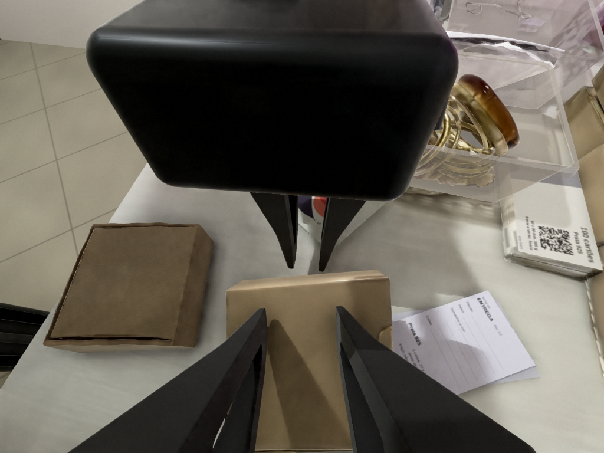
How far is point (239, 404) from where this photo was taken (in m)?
0.09

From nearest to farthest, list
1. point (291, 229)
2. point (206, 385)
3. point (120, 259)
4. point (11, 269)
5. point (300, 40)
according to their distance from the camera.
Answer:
point (300, 40) < point (206, 385) < point (291, 229) < point (120, 259) < point (11, 269)

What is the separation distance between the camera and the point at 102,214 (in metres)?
1.11

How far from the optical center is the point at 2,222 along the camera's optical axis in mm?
1108

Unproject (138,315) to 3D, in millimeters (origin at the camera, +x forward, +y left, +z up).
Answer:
(149, 94, -51)

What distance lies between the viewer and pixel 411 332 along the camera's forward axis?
0.17m

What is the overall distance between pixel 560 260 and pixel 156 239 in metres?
0.27

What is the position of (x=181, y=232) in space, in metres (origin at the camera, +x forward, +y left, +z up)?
(0.174, 0.081, -0.004)

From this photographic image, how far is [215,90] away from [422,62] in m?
0.02

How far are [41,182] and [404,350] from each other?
1667 millimetres

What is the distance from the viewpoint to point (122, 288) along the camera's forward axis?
6.17 inches

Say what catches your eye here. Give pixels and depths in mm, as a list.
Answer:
- small kraft box (110, 312): 150 mm
- chunky bracelet (469, 81): 196 mm

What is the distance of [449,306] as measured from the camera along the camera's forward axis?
6.87 inches

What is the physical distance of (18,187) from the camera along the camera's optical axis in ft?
3.92

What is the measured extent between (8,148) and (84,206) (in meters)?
0.64

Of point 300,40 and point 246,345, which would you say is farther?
point 246,345

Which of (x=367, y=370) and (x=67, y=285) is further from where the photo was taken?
(x=67, y=285)

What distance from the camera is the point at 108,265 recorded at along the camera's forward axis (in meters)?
0.16
